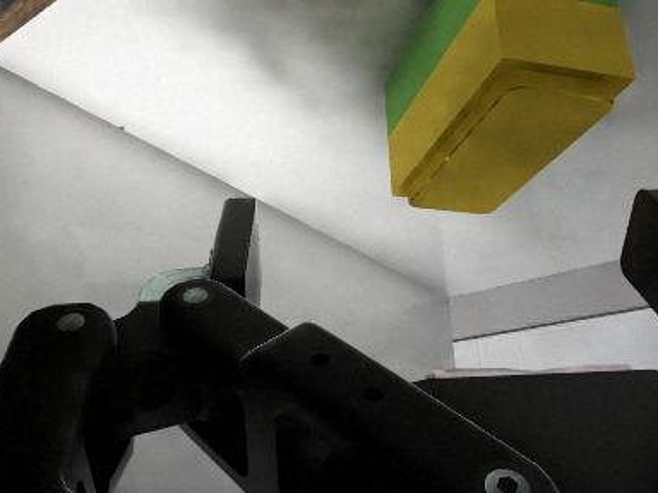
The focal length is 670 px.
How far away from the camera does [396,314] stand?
352 millimetres

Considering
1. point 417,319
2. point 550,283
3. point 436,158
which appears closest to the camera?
point 436,158

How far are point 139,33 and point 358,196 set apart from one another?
122mm

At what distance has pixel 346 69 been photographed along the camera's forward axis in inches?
7.84

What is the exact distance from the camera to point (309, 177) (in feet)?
0.86

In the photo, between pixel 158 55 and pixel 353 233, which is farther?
pixel 353 233

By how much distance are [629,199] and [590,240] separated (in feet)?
0.15

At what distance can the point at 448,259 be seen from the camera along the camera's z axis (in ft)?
1.15

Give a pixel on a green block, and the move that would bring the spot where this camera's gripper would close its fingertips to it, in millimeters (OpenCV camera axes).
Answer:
[446,23], offset (3, -45, 0)

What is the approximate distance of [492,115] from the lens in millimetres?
147

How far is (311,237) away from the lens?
0.993 feet

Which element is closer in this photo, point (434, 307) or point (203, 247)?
point (203, 247)

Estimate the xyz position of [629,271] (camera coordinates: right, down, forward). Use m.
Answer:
(0.069, 0.006, 0.155)

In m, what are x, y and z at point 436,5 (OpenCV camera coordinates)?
(0.027, -0.062, 0.172)

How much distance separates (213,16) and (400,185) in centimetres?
6.8

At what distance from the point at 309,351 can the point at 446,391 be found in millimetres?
20

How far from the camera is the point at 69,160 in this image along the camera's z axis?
0.20 metres

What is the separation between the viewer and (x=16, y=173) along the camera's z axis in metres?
0.19
